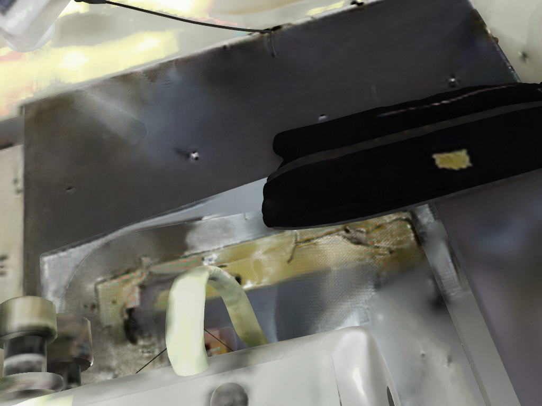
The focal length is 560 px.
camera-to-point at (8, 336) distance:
175 millimetres.
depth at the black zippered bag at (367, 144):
458 millimetres.
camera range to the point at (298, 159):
472 millimetres.
